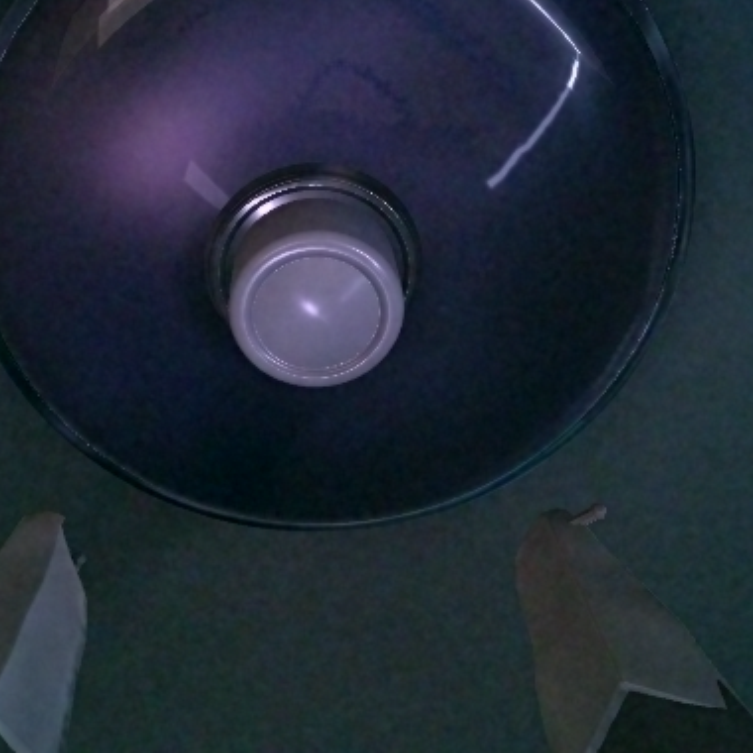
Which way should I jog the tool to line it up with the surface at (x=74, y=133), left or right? Left, as far as I can tell.
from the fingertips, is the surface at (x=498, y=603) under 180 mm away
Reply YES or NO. YES
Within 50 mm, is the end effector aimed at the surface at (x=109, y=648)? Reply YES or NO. NO
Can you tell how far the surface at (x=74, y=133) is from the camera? The camera is 147 mm from the surface at (x=74, y=133).
